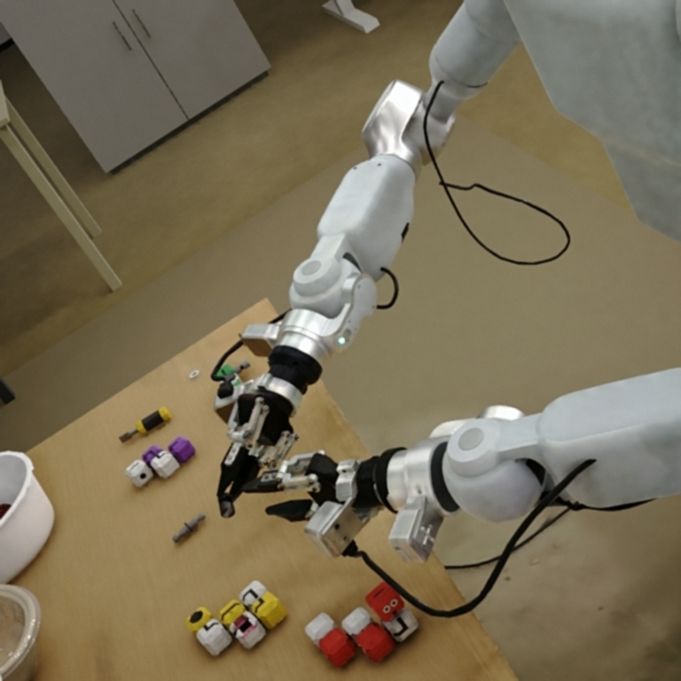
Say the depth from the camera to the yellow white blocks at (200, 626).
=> Roughly 4 feet.
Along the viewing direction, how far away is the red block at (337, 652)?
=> The red block at (337, 652) sits about 4 feet away.
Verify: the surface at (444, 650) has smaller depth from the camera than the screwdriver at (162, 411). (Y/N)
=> Y.
